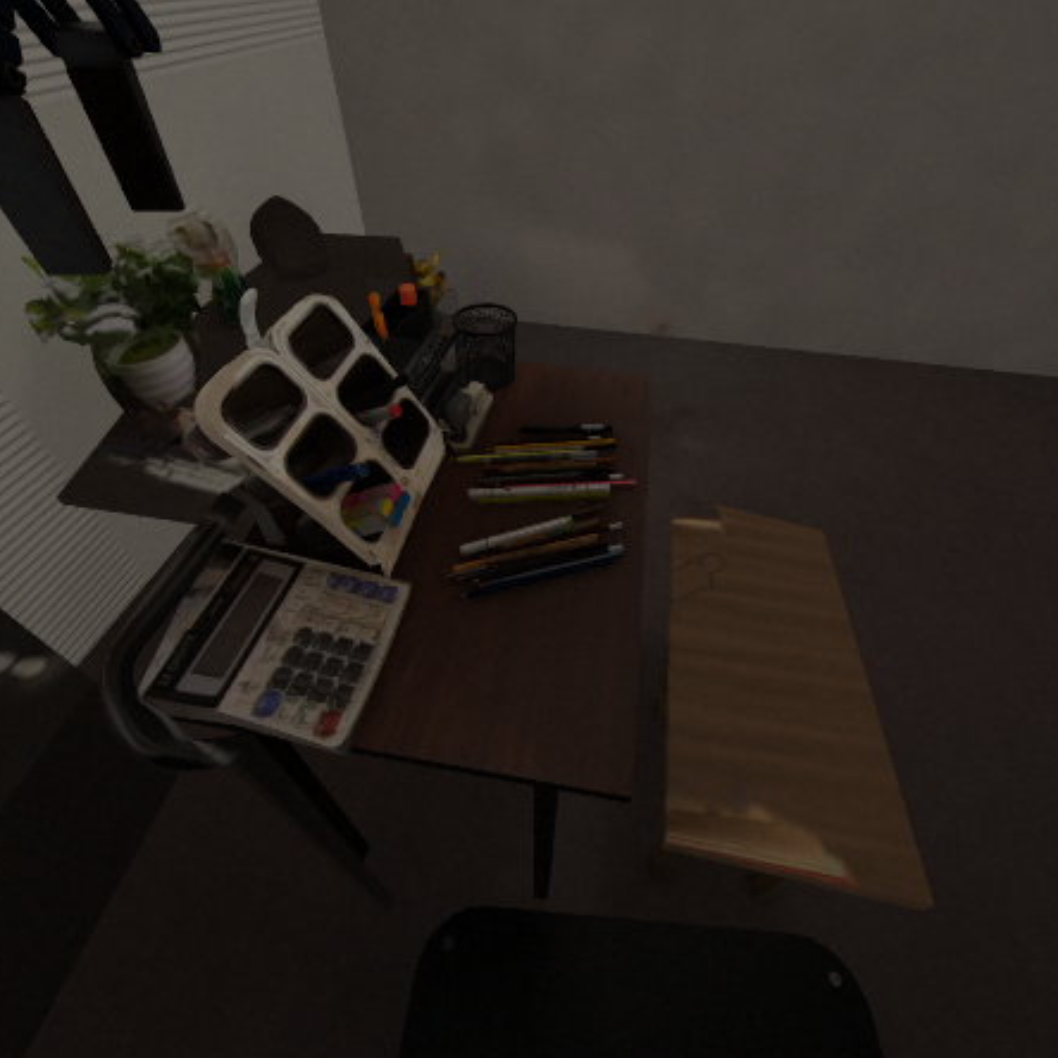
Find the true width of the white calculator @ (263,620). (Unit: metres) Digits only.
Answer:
0.183
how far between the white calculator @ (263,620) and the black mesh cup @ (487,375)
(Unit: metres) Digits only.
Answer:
0.463
